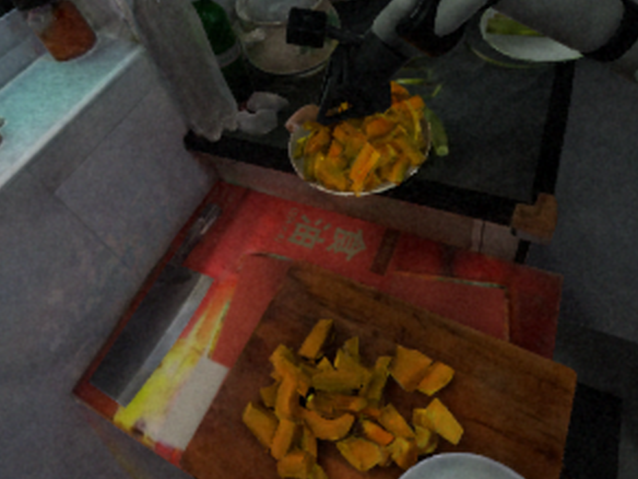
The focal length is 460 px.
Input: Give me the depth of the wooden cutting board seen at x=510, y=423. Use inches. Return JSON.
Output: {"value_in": 22}
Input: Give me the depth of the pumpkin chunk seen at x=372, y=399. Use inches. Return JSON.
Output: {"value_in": 23}
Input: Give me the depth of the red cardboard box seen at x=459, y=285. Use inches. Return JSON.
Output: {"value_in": 27}
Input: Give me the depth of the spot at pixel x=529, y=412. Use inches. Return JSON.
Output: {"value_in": 22}
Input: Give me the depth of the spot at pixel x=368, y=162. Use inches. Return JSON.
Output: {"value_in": 23}
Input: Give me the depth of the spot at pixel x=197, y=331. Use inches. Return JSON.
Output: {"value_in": 29}
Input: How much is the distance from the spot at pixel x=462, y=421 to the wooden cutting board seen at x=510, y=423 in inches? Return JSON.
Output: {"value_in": 2}
